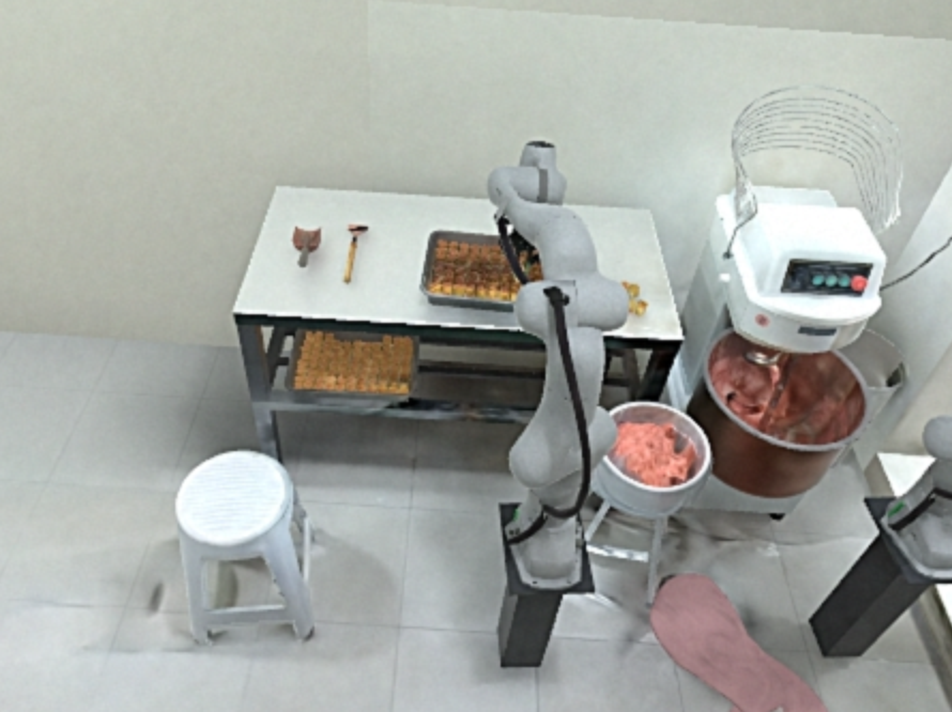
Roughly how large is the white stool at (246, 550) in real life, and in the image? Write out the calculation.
True size ≈ 47.9 cm
Opposite edges: (240, 451), (252, 624)
Apparent size = √((252 - 240)² + (624 - 451)²) = 173 px
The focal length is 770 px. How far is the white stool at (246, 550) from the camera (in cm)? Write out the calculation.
Depth = focal length × true size / apparent size = 770 × 47.9 / 173 = 213.2 cm
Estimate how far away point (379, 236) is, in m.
2.298
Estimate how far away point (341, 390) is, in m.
2.291
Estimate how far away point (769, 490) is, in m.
2.219
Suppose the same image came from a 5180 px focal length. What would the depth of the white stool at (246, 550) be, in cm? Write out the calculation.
Depth = focal length × true size / apparent size = 5180 × 47.9 / 173 = 1434.2 cm
